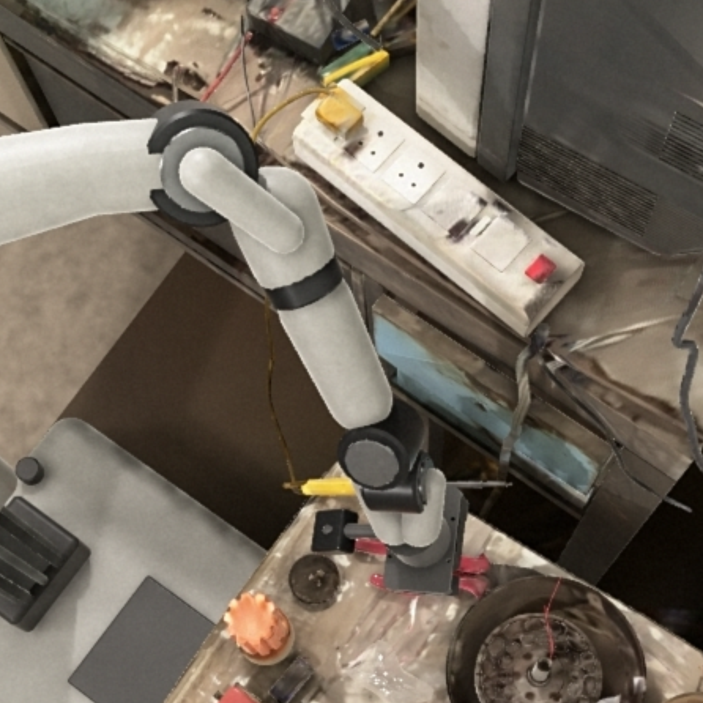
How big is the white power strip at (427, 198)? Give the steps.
Real size ≈ 30.4 cm
Endpoints: (310, 105), (557, 302)
Apparent size = √((557 - 310)² + (302 - 105)²) = 316 px
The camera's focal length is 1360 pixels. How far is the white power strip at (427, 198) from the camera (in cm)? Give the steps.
Depth = focal length · real size / apparent size = 1360 · 30.4 / 316 = 130.8 cm
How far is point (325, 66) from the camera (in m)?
1.399
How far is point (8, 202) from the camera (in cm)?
98.4
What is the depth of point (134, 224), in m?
2.448
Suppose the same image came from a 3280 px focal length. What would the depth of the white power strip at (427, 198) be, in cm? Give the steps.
Depth = focal length · real size / apparent size = 3280 · 30.4 / 316 = 315.5 cm
